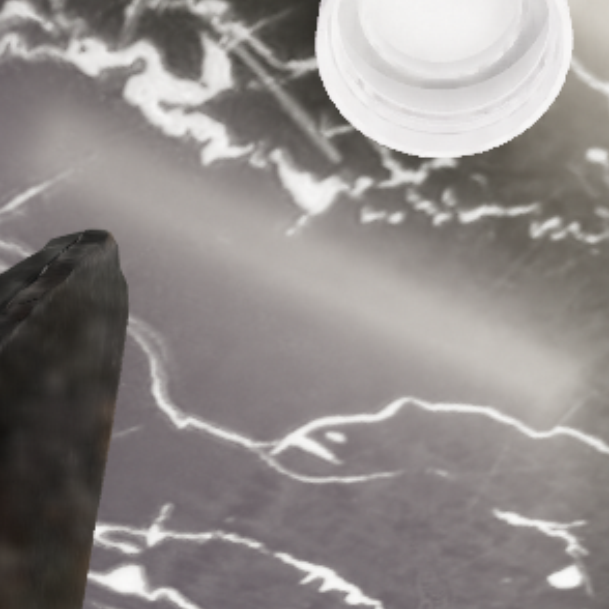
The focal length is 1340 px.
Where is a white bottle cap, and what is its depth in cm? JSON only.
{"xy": [425, 27], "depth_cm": 17.3}
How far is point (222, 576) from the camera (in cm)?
25.4
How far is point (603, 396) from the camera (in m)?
0.219
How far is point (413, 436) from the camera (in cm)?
22.7
